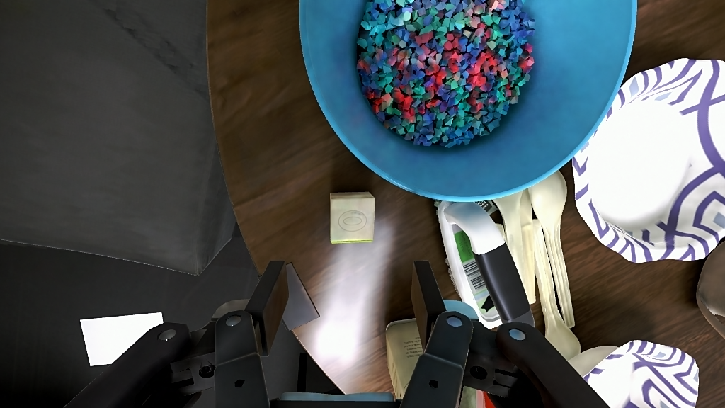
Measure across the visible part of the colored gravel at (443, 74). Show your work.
Actual span ≈ 11.7 cm
Opposite edges: (359, 74), (527, 74)
Span in pixels = 527 − 359 = 168 px
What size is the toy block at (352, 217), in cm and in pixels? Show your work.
Actual span ≈ 2.9 cm
Opposite edges: (329, 217), (374, 217)
Span in pixels = 374 − 329 = 45 px
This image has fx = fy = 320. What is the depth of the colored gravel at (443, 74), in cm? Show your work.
Distance from the camera = focal length × actual span ÷ span in pixels = 320 × 11.7 ÷ 168 = 22.3 cm
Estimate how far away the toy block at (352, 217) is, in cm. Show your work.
Distance from the camera = focal length × actual span ÷ span in pixels = 320 × 2.9 ÷ 45 = 20.6 cm
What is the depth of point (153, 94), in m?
0.79
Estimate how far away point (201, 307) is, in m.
1.29
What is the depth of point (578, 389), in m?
0.08
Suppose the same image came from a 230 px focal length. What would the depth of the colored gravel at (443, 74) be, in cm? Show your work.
Distance from the camera = focal length × actual span ÷ span in pixels = 230 × 11.7 ÷ 168 = 16.0 cm
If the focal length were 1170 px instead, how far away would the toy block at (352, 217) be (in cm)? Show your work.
Distance from the camera = focal length × actual span ÷ span in pixels = 1170 × 2.9 ÷ 45 = 75.4 cm
